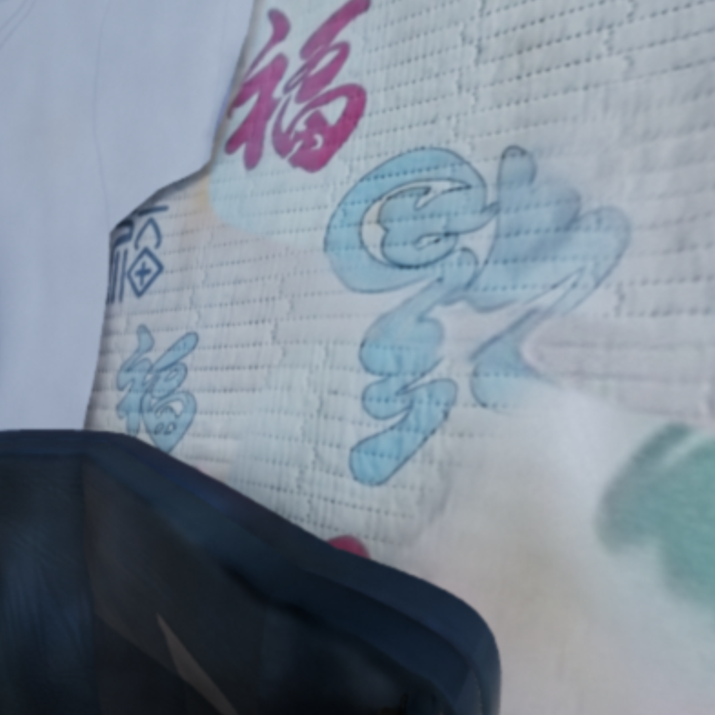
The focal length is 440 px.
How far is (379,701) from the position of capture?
3.41 inches

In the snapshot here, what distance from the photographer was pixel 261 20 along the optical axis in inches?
12.27

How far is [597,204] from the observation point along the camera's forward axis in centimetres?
16.6

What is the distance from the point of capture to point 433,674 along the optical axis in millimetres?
84

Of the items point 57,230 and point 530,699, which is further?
point 57,230

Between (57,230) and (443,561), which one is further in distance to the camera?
(57,230)

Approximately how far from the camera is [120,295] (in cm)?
32.5

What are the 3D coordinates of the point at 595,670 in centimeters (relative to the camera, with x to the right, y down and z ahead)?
(8.4, 11.0, 12.7)

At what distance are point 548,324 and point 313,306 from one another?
117 mm

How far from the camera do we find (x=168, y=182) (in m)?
0.310

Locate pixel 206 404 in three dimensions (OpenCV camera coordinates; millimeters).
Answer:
(-77, 29, 258)

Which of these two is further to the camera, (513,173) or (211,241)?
(211,241)

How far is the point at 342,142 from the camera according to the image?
0.828 feet

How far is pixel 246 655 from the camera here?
0.112 m

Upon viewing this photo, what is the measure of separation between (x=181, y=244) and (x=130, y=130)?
0.100 meters

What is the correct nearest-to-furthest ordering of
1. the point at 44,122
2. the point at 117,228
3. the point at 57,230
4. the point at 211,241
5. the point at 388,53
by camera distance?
the point at 388,53 < the point at 211,241 < the point at 117,228 < the point at 57,230 < the point at 44,122

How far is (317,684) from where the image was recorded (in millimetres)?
96

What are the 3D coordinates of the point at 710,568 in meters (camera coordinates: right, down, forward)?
(0.116, 0.069, 0.116)

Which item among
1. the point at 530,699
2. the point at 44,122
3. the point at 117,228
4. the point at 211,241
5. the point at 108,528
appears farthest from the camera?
the point at 44,122

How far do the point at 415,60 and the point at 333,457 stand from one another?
0.199 metres

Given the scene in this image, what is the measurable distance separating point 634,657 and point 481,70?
0.252 m

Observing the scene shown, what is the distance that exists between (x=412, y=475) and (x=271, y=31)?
0.280 m

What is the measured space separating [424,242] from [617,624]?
173mm
